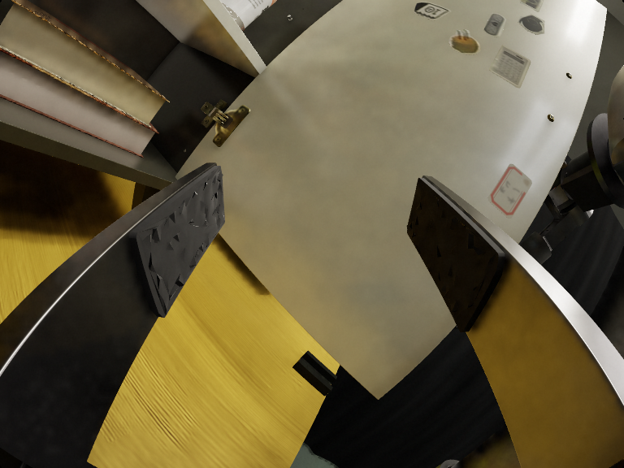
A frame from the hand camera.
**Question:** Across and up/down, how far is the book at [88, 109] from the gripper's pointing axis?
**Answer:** Left 24.5 centimetres, up 5.9 centimetres.

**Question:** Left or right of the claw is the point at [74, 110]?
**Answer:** Left.

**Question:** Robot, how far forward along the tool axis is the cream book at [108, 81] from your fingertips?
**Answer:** 15.6 centimetres.

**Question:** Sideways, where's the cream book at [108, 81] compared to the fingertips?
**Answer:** Left 22.4 centimetres.

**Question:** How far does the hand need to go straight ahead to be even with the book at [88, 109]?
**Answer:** 14.0 centimetres.

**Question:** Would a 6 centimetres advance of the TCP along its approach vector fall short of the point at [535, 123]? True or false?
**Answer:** True.

